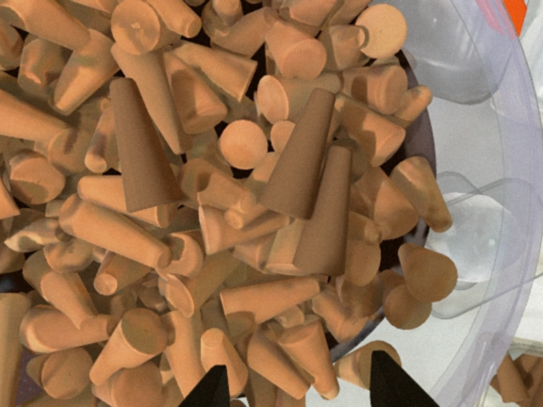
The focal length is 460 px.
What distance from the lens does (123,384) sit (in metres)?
0.149

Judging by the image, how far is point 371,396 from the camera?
0.348 feet

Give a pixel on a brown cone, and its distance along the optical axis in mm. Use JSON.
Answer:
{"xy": [152, 172], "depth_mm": 138}

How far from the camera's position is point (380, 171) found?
6.61 inches

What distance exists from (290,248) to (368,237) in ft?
0.089

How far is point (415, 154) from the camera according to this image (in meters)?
0.180

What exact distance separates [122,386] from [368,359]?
0.262 ft

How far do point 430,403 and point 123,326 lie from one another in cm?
10.1

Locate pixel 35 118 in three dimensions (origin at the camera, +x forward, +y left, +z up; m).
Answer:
(0.154, 0.076, 0.028)

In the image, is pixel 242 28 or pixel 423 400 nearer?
pixel 423 400

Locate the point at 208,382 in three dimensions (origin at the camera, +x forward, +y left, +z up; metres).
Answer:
(0.097, 0.013, -0.038)

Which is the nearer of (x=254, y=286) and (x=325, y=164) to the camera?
(x=325, y=164)

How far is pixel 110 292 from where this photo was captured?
146 millimetres

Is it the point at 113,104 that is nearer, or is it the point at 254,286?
the point at 113,104

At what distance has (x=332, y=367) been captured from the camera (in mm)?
168

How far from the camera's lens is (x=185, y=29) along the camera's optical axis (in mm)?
151

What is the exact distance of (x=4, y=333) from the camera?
158mm

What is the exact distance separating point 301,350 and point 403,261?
0.156ft
